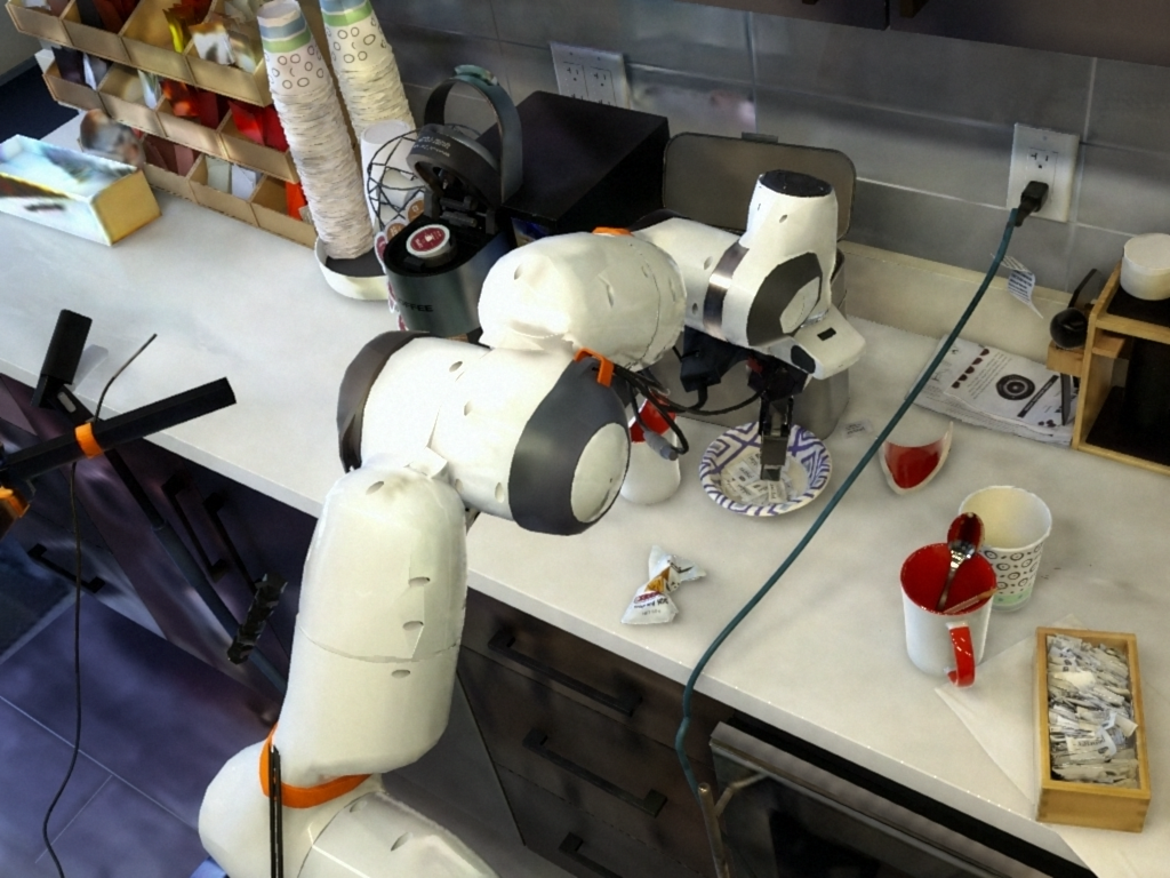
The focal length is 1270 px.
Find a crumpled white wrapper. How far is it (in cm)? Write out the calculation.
Position in the image: (667, 566)
Edge pixels: (652, 624), (681, 556)
Span in the image = √((681 - 652)² + (624 - 556)²) = 74 px
True span ≈ 8.6 cm
Distance from the camera = focal length × true span / span in the image = 1270 × 8.6 / 74 = 147.6 cm
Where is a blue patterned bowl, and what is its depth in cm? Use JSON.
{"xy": [804, 472], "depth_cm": 150.1}
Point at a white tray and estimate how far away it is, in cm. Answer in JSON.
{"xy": [354, 279], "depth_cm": 186.7}
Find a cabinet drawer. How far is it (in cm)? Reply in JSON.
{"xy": [583, 833], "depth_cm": 186.4}
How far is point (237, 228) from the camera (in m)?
2.120
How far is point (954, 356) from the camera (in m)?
1.598
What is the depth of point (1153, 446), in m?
1.431
